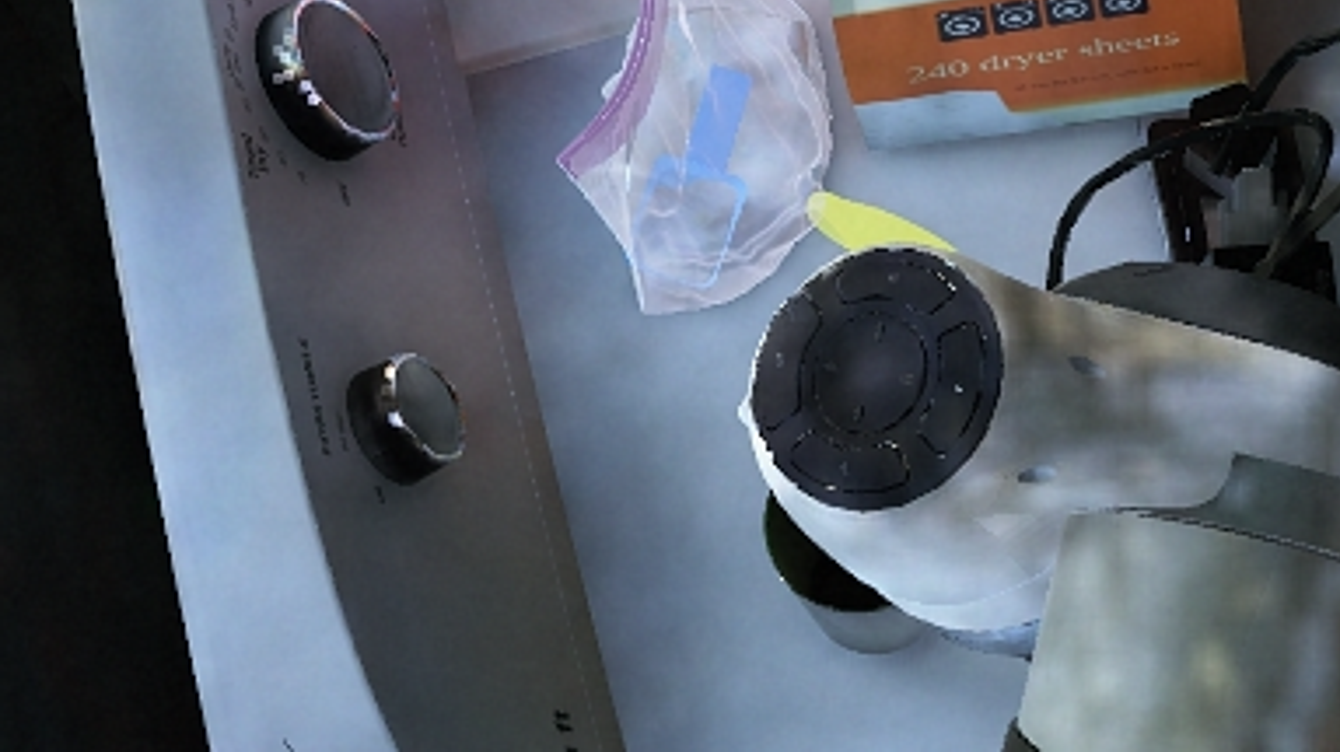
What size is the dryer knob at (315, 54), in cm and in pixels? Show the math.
Real size ≈ 6.8 cm
Edges: (290, 3), (363, 149)
Size in the image = sqrt((363 - 290)^2 + (149 - 3)^2) = 163 px
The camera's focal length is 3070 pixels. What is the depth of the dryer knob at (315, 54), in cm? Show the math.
Distance = focal length * real size / size in the image = 3070 * 6.8 / 163 = 128.1 cm
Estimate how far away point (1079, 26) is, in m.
1.302
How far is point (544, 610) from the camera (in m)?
1.278
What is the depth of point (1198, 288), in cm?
80.0
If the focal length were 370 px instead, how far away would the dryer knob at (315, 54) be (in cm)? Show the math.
Distance = focal length * real size / size in the image = 370 * 6.8 / 163 = 15.4 cm
